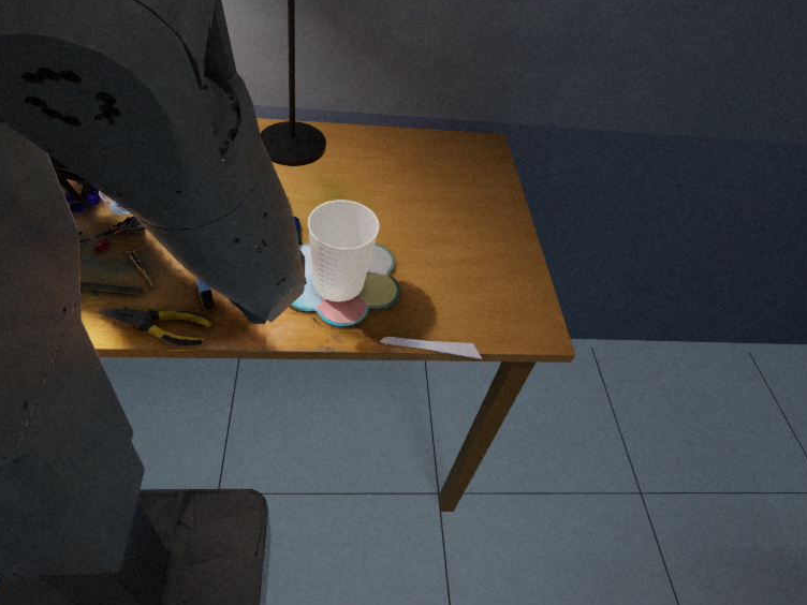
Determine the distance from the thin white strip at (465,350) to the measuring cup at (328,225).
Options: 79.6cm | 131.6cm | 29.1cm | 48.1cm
29.1cm
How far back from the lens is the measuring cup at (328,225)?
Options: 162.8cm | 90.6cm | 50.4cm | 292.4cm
90.6cm
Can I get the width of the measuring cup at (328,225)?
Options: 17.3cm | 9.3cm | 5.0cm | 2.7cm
9.3cm
